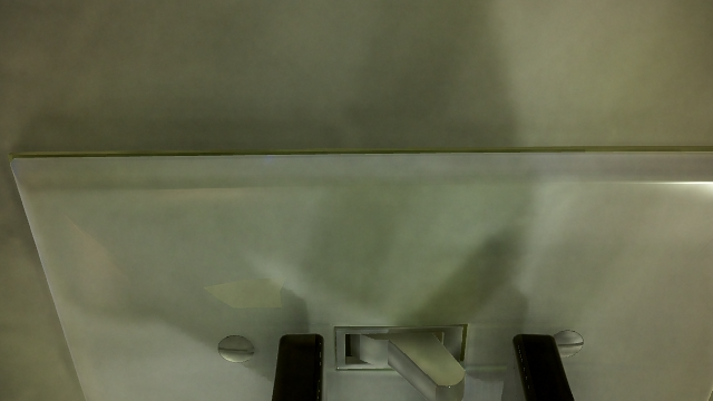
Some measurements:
is the spot at (56,152) left of the jaws
Write 1 for yes and 0 for no.
1
Identify whether the spot at (636,150) is left or right of the gripper in the image.
Right.
Is the spot at (257,149) to the gripper's left or to its right?
Left.
find the forward offset of the spot at (56,152) from the fingertips along the gripper's pointing direction
[inches]
0.3 inches.
Along the gripper's forward direction, how far do the fingertips have left to the spot at (257,149)? [inches]
0.3 inches.
